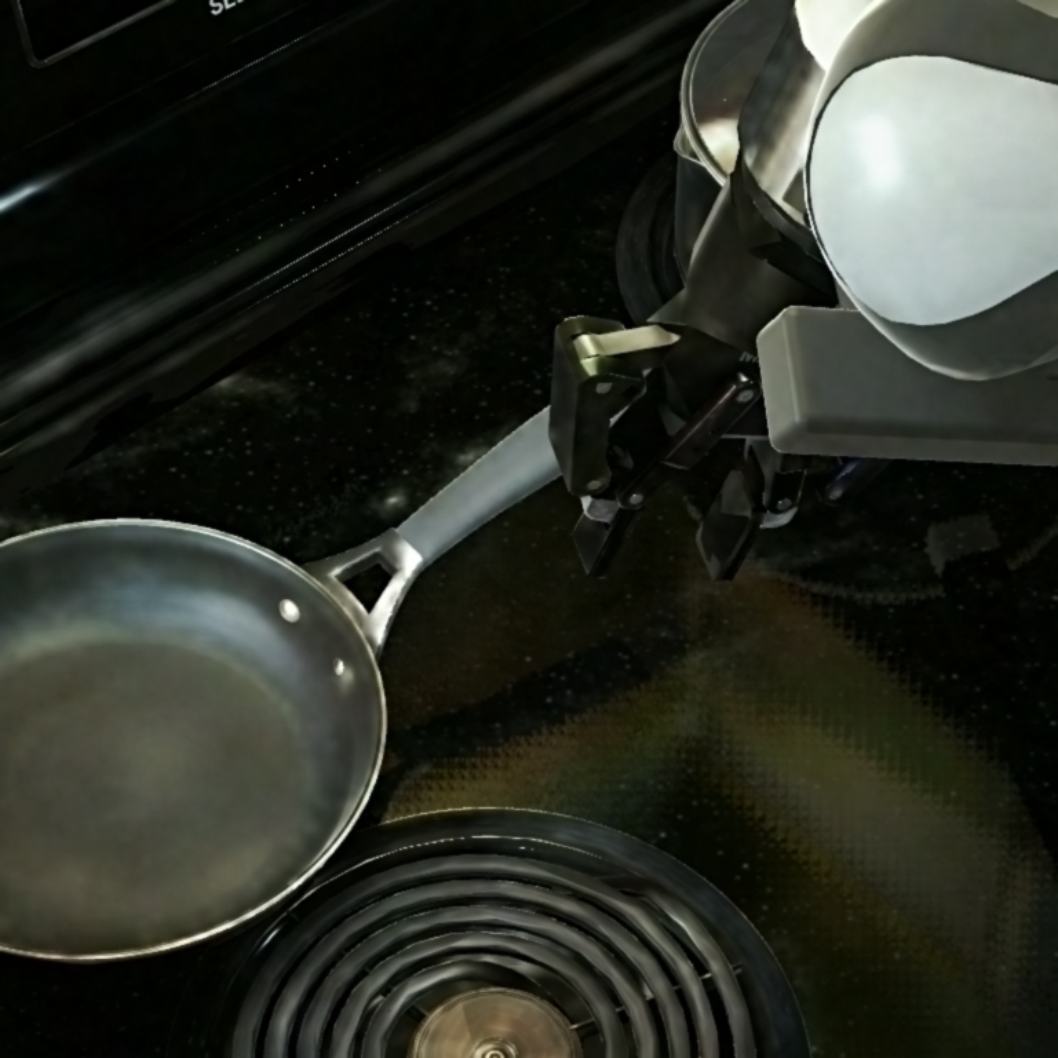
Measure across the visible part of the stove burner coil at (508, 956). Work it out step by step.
True size ~ 16.9 cm
Edge pixels: (270, 956), (724, 956)
Size in pixels = 724 - 270 = 454 px
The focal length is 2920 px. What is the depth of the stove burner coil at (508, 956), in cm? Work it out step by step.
Distance = focal length * true size / size in pixels = 2920 * 16.9 / 454 = 108.7 cm
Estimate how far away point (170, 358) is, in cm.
132.1
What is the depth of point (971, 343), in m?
0.72
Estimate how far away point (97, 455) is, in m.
1.28
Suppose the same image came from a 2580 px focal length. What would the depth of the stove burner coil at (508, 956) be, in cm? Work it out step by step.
Distance = focal length * true size / size in pixels = 2580 * 16.9 / 454 = 96.0 cm
